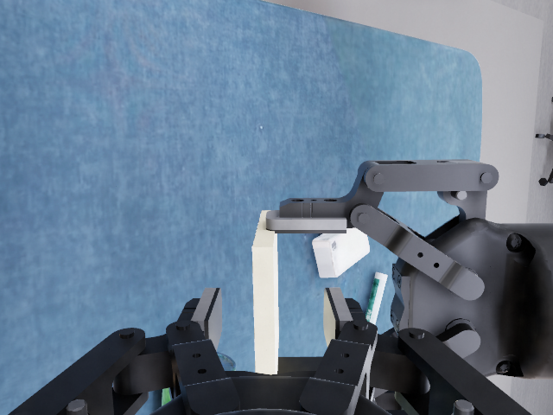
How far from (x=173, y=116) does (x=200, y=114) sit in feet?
0.095

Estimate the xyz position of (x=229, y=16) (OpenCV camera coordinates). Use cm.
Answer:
(-4.5, -18.1, 45.2)

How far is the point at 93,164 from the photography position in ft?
1.244

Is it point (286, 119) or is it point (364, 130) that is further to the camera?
point (364, 130)

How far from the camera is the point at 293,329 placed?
1.887 feet

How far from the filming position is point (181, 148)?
0.434 meters

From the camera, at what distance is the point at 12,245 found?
0.345 meters

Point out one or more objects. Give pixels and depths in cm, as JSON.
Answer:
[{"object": "white marker", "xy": [373, 310], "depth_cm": 66.6}]

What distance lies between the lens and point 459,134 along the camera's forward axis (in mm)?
812

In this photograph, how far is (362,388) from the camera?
14.6 cm

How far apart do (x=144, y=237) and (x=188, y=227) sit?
4.6 centimetres

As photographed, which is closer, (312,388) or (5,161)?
(312,388)

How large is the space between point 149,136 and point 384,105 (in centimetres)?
35.7

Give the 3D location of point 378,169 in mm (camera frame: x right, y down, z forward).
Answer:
(46, -17, 212)

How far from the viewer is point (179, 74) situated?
422 mm

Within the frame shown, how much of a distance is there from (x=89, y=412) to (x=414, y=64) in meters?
0.662

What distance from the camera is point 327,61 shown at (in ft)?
1.823

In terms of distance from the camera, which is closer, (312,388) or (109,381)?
(312,388)
